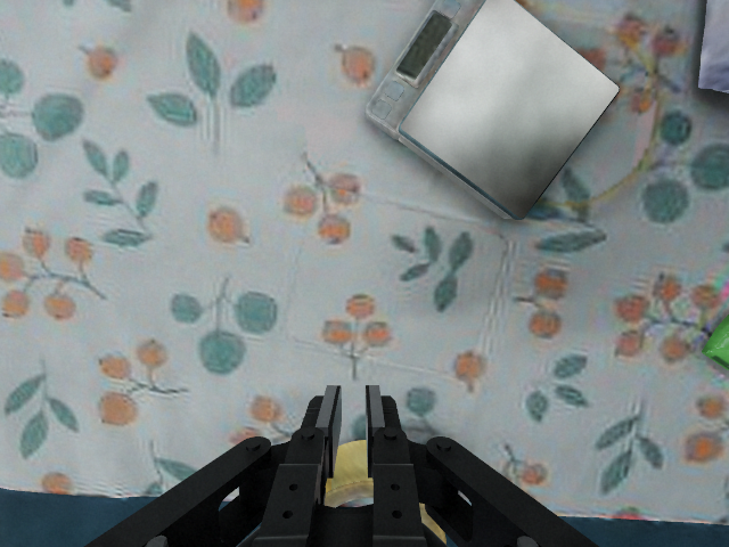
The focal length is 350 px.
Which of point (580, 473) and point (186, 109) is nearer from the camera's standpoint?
point (186, 109)

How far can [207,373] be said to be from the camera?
9.94 inches

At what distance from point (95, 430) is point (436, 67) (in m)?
0.343

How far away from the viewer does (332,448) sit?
0.448ft

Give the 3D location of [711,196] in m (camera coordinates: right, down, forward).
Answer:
(0.237, -0.053, 0.240)

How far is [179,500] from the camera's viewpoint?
0.325 feet

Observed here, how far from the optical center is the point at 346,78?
0.741 ft

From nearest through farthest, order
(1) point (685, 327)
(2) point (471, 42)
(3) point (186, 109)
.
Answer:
1. (2) point (471, 42)
2. (3) point (186, 109)
3. (1) point (685, 327)

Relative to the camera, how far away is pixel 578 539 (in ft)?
0.286

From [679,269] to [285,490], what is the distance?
0.960 ft

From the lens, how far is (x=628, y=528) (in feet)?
0.907

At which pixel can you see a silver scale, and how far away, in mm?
[501,129], 213 mm

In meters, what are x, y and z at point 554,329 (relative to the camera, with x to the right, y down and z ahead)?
(0.136, 0.040, 0.252)

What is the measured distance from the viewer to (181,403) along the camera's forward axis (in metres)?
0.255

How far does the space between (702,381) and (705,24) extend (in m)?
0.240

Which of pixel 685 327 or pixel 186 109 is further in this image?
pixel 685 327

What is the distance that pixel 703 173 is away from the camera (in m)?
0.238

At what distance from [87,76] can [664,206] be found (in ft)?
1.281
